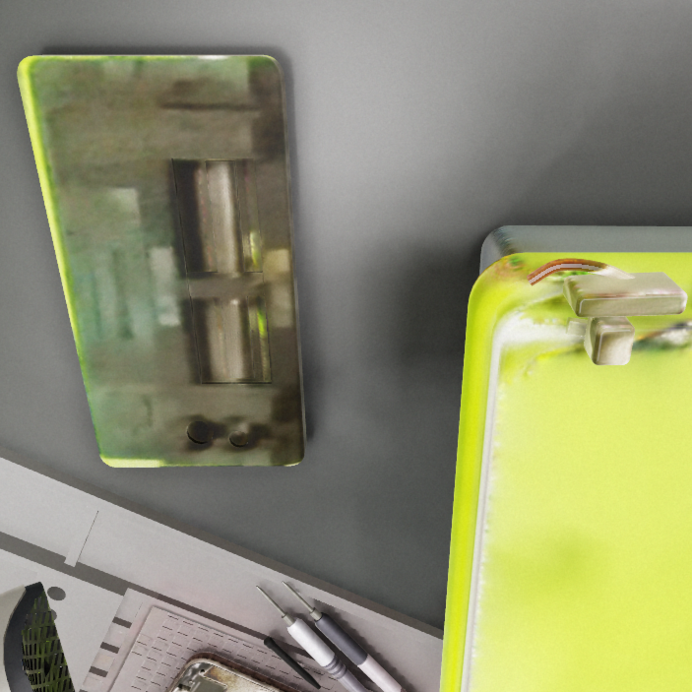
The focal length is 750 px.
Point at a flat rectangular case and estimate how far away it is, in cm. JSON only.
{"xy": [217, 361], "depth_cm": 26.8}
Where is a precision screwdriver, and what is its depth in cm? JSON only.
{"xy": [327, 621], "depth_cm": 33.0}
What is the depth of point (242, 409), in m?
0.276
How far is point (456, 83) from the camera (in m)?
0.235
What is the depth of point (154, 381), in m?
0.270
